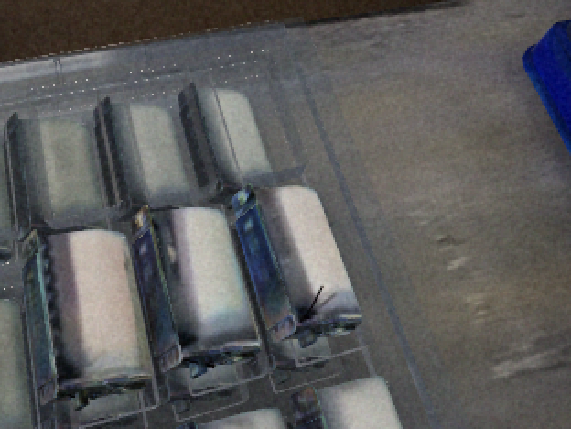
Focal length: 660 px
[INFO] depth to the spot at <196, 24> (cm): 137
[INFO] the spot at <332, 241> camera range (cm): 32
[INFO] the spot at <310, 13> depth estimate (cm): 143
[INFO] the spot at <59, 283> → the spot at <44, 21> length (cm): 120
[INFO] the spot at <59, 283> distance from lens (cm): 29
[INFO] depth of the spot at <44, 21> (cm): 133
